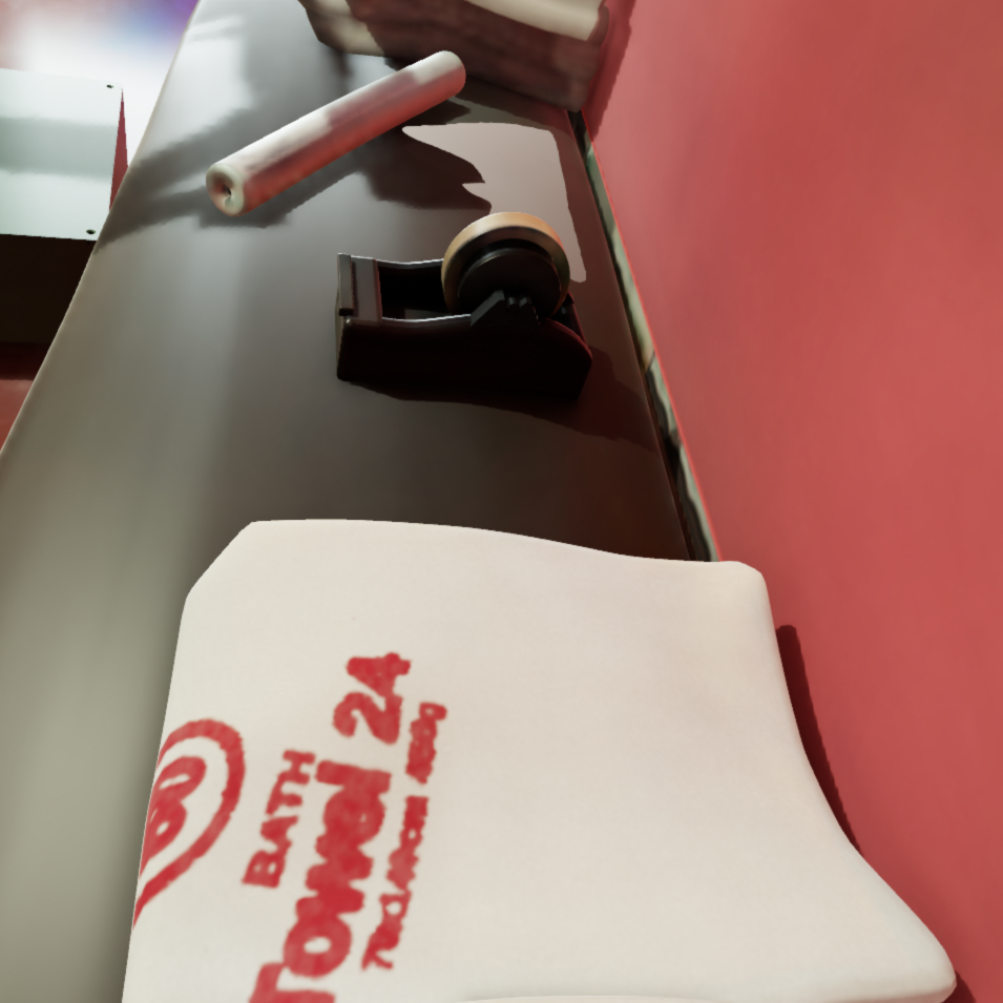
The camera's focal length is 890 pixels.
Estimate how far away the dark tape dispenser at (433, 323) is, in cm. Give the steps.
True size ≈ 18.5 cm
Edge pixels: (335, 315), (583, 336)
Size in the image = √((583 - 335)² + (336 - 315)²) = 249 px
Depth = focal length · true size / size in the image = 890 · 18.5 / 249 = 66.1 cm
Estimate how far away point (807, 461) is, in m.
0.525
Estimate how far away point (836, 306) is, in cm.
51.3
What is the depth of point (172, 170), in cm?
87.2
